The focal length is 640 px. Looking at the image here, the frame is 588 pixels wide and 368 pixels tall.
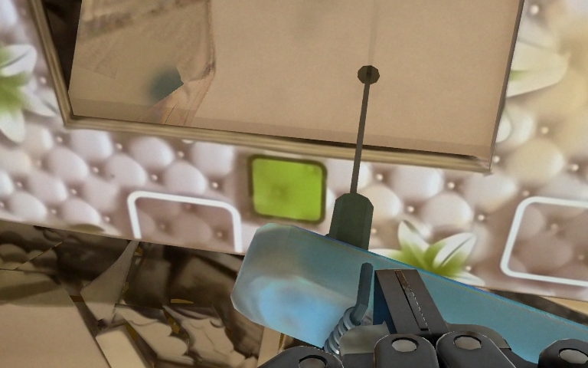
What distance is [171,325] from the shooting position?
1.182 meters

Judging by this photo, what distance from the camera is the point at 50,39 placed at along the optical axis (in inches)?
19.05

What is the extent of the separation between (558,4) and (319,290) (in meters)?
0.240

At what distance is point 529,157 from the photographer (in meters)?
0.458

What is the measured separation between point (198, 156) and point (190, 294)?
2.392 feet

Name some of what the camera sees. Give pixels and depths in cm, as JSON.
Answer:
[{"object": "tapered scrap", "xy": [113, 278], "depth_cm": 111.6}, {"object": "beige strip", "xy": [125, 350], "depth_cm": 110.9}]

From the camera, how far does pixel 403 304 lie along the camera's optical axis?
145 millimetres

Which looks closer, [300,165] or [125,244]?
[300,165]

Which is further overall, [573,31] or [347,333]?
[573,31]

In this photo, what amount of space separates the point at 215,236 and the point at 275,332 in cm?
58.8

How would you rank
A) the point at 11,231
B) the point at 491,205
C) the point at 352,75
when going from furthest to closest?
the point at 11,231, the point at 491,205, the point at 352,75

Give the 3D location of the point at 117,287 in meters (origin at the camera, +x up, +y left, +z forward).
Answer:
(-0.182, 0.313, 1.127)

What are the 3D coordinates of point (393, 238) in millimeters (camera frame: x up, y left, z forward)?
(-46, -84, 534)

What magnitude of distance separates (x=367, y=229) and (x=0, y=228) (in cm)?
93.6

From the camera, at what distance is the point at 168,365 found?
1.164 m

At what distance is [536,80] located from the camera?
41.9cm

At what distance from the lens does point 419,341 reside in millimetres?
124

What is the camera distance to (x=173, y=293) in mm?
1196
